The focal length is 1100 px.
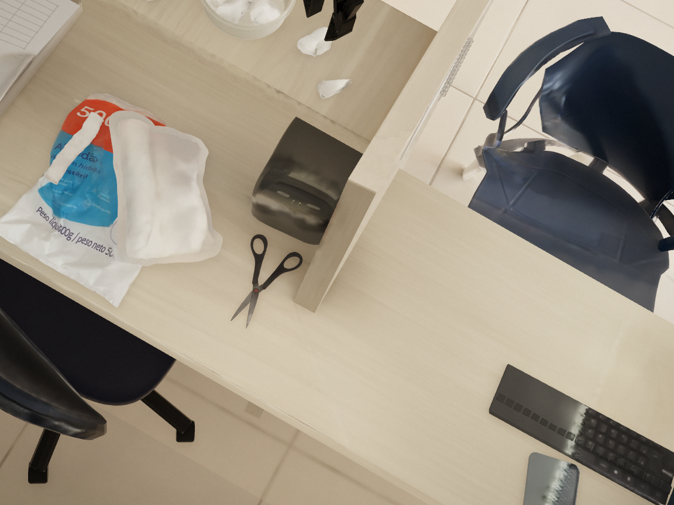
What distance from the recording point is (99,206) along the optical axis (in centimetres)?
184.4

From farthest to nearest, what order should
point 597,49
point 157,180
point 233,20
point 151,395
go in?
point 151,395 → point 597,49 → point 157,180 → point 233,20

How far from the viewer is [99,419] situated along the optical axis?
5.893 ft

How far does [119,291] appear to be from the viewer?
1.79 metres

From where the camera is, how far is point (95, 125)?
1.87 metres

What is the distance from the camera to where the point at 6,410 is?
158.2 cm

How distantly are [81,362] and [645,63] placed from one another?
4.152 feet

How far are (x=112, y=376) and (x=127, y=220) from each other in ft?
1.23

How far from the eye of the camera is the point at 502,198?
2365mm

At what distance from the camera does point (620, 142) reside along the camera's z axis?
2414 millimetres

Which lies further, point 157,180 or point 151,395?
point 151,395

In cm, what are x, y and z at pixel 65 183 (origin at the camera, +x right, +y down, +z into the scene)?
(-45.5, -11.5, 184.2)

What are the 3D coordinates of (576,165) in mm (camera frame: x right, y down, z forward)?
(533, -195, 2457)

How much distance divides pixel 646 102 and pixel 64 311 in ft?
4.12

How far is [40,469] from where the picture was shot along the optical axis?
233.4 centimetres

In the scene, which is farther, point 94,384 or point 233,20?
point 94,384

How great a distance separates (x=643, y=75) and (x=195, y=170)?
0.98 meters
